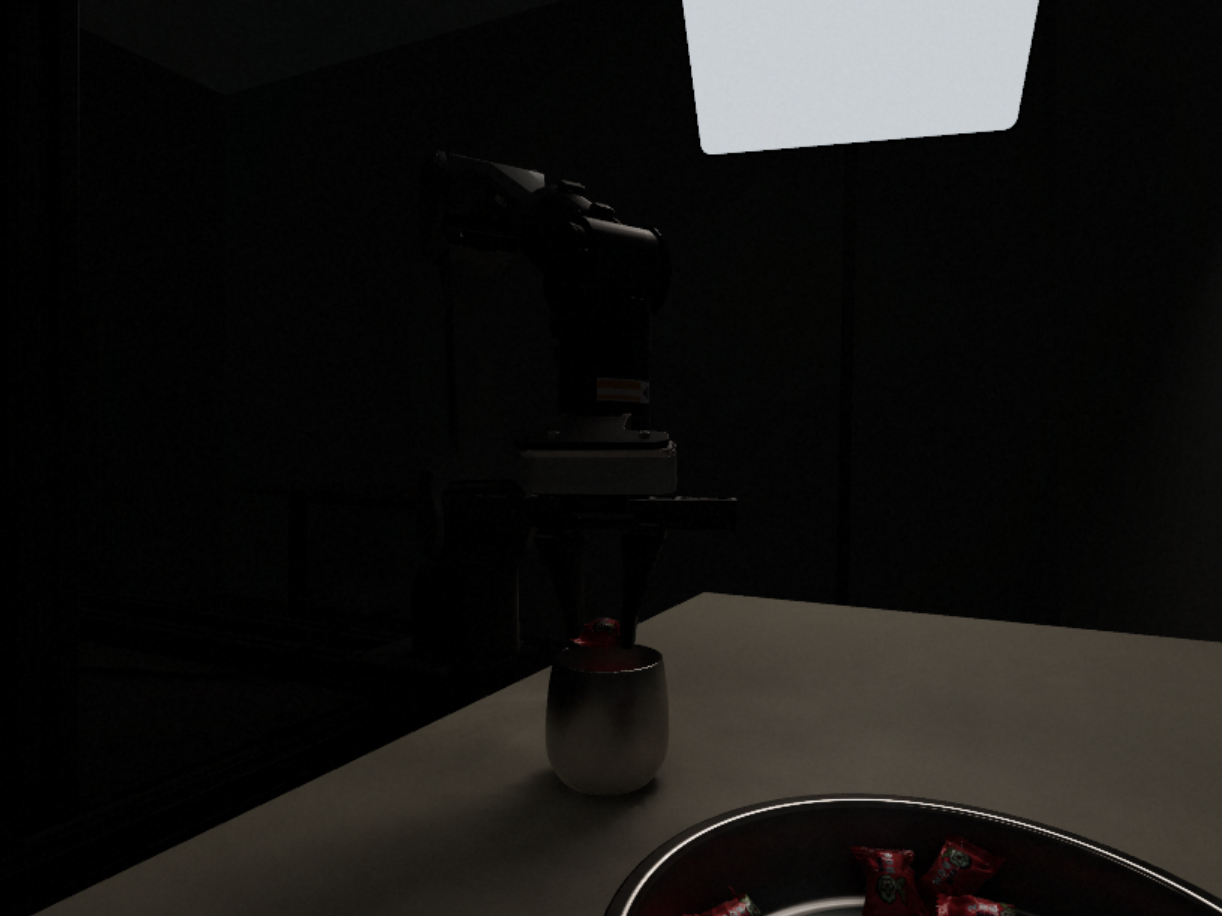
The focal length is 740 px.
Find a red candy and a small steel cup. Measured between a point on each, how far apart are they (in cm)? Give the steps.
Red candy: pixel (957, 874), depth ≈ 30.9 cm
Small steel cup: pixel (619, 729), depth ≈ 41.0 cm
Offset across the image ≈ 14.9 cm
Depth offset = 41.0 - 30.9 = 10.1 cm
Total distance = √(offset across the image² + depth offset²) = √(14.9² + 10.1²) = 18.0 cm
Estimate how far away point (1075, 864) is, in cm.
30.4
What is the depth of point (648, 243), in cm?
44.3
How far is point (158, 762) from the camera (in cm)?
50.7
